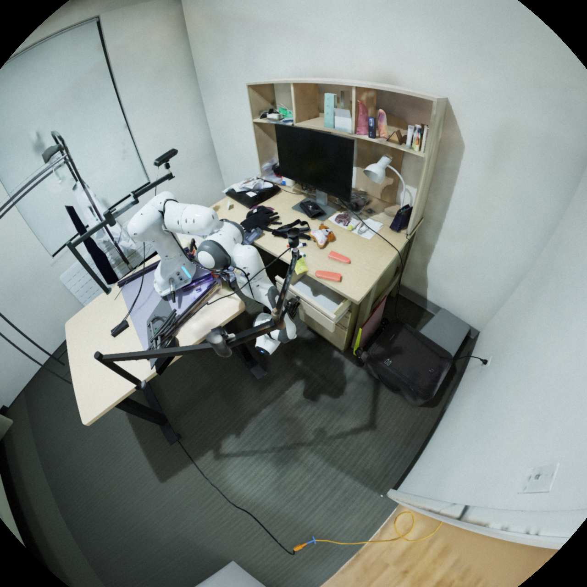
Question: Tell me the distance from the viewpoint to the white desk lamp at (373,170).
Answer: 3.9 ft

Question: Relative to the camera, is the white box at (344,125) farther off than the computer monitor at (307,165)? True or false?
Answer: False

Question: Quick one: depth of the black suitcase at (387,356)?
Answer: 4.8 ft

Question: How much distance lies between the black glove at (252,220) and the black suitcase at (387,356), point to point?
Answer: 3.7 ft

Question: By what amount is the black glove at (252,220) deeper than point (331,172)?
Answer: 0.7 ft

Question: What depth would a depth sensor at the camera report for point (578,325)?
Answer: 1.3 ft

